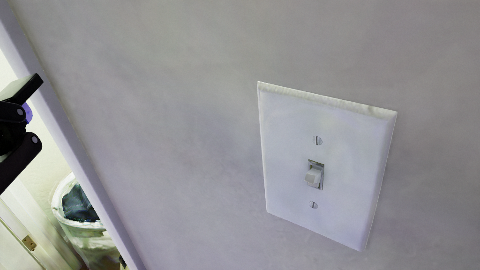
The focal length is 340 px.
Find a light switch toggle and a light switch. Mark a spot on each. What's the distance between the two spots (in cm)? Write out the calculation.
Light switch toggle: pixel (313, 179), depth ≈ 21.0 cm
Light switch: pixel (347, 142), depth ≈ 19.3 cm
Offset in the image plane ≈ 2.8 cm
Depth offset = 21.0 − 19.3 = 1.7 cm
Straight-line distance = √(offset in the image plane² + depth offset²) = √(2.8² + 1.7²) = 3.3 cm
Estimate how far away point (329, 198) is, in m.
0.232
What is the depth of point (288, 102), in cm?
19.9
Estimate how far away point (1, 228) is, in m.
1.210
